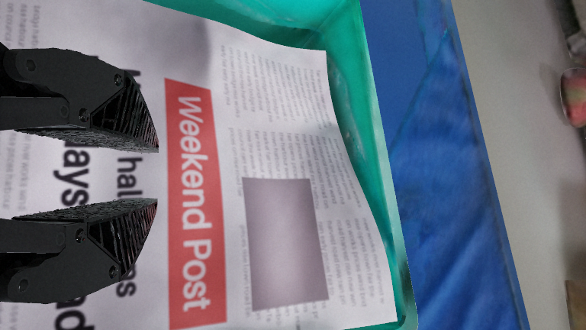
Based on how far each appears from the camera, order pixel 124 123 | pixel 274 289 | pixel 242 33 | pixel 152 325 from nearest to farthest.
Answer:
pixel 124 123
pixel 152 325
pixel 274 289
pixel 242 33

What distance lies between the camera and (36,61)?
0.344 ft

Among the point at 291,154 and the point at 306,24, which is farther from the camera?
the point at 306,24

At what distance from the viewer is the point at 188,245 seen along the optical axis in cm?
23.9

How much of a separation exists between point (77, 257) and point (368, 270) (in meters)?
0.203

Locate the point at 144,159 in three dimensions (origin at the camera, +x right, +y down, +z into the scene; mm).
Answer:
(-92, -4, 240)

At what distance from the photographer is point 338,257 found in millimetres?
280

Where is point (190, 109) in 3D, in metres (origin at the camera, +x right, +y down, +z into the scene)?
(-0.070, -0.038, 0.266)

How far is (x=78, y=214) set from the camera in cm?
13.6

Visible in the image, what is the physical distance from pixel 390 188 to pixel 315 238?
7.6 cm

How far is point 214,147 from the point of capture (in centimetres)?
26.6

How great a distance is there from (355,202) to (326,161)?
0.130ft

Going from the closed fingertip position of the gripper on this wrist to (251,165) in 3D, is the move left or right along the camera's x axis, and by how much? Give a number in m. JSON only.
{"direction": "right", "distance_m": 0.043}

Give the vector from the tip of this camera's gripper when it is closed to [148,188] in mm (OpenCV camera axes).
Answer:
(-16, 9, 41)

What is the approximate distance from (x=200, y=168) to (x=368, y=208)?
0.134m

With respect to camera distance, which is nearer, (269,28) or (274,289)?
(274,289)

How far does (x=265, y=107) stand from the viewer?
30.7 centimetres

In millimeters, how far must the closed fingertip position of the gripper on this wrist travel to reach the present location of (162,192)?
45

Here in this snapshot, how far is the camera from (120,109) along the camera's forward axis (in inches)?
5.82

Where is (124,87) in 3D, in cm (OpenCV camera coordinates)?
(-6.4, -3.0, 14.8)

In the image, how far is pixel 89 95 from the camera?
0.127 metres

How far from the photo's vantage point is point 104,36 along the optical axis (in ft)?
0.825

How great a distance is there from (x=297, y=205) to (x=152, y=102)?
4.82 inches

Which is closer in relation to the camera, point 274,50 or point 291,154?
point 291,154

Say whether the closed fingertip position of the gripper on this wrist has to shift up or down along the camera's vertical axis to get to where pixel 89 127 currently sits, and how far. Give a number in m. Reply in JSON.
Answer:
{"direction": "up", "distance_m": 0.018}

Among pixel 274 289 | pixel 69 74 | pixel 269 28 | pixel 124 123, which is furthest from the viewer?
pixel 269 28

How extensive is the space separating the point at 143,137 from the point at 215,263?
10.6cm
